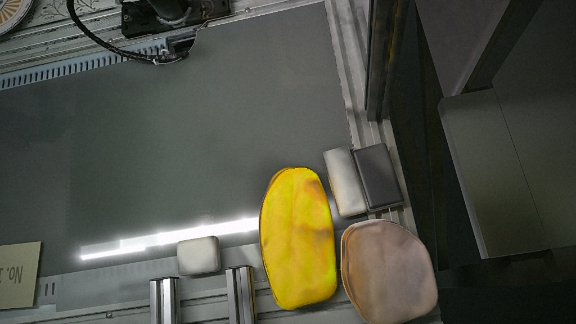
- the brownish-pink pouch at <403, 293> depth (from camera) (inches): 18.2
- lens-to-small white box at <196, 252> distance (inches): 20.9
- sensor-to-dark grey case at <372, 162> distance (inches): 21.0
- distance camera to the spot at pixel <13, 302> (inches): 22.5
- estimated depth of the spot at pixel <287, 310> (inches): 20.5
